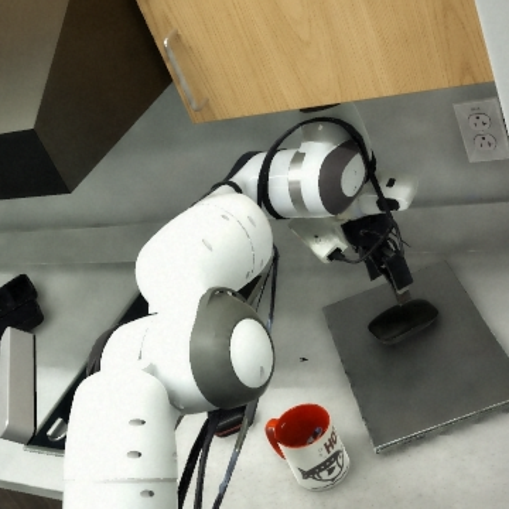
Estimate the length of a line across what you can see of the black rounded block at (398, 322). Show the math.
Physical size ≈ 11.1 cm
Edges: (373, 336), (432, 304)
Size in pixels = sqrt((432 - 373)^2 + (336 - 304)^2) = 67 px
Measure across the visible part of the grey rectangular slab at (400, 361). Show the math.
Physical size ≈ 23.1 cm
Edges: (348, 381), (490, 328)
Size in pixels = sqrt((490 - 348)^2 + (381 - 328)^2) = 152 px
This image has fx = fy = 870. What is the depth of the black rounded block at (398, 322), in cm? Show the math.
Depth = focal length * physical size / size in pixels = 870 * 11.1 / 67 = 144.1 cm
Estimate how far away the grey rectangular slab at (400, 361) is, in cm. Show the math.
Depth = focal length * physical size / size in pixels = 870 * 23.1 / 152 = 132.2 cm
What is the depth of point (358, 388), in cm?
134.9
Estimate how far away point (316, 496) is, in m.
1.244
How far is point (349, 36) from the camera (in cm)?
99.6
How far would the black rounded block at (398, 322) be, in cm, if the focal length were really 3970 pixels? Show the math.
Depth = focal length * physical size / size in pixels = 3970 * 11.1 / 67 = 657.7 cm
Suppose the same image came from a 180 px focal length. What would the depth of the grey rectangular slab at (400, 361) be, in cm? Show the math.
Depth = focal length * physical size / size in pixels = 180 * 23.1 / 152 = 27.4 cm
